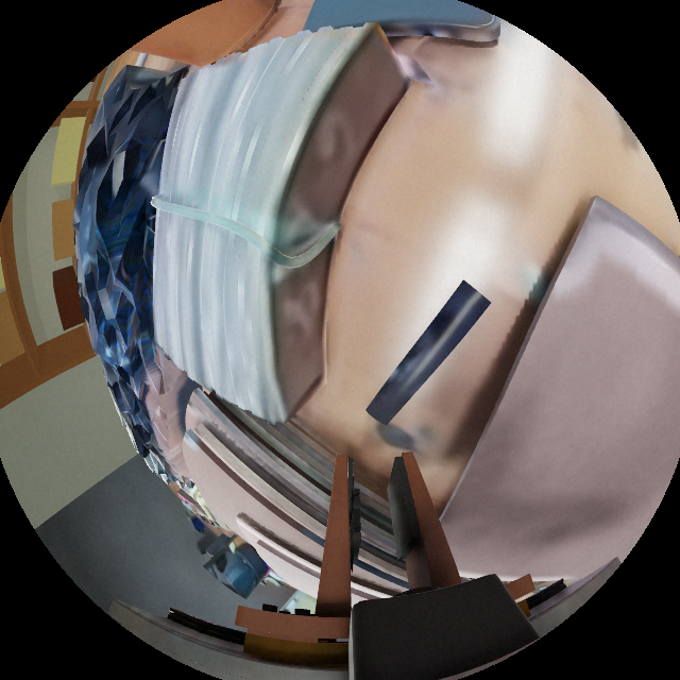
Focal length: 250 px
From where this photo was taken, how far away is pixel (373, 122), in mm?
Maybe 55 mm.
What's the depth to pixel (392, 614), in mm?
It's roughly 17 mm from the lens.
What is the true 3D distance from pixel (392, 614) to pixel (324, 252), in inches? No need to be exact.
roughly 4 in
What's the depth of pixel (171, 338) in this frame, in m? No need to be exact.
About 0.09 m from the camera.
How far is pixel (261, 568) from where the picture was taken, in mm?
Depth: 379 mm.
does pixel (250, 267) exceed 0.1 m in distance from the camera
No.
